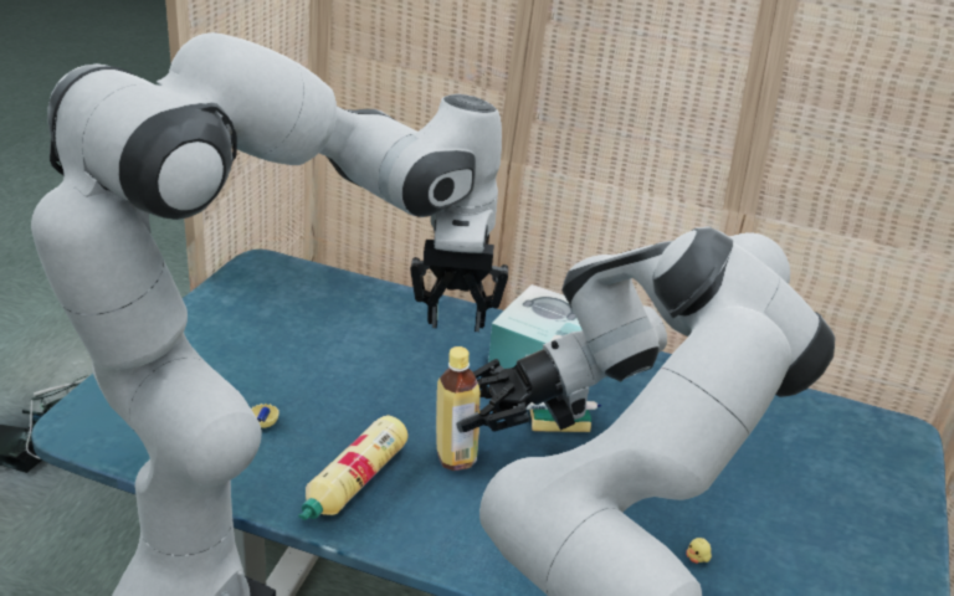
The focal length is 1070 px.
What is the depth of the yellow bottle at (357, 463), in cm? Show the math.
Real size ≈ 5.7 cm
Edges: (344, 450), (371, 477)
Apparent size = √((371 − 344)² + (477 − 450)²) = 38 px
Distance from the camera = focal length × real size / apparent size = 1070 × 5.7 / 38 = 160.5 cm
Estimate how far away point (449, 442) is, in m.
1.621
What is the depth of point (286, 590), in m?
2.332
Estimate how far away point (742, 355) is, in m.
1.047
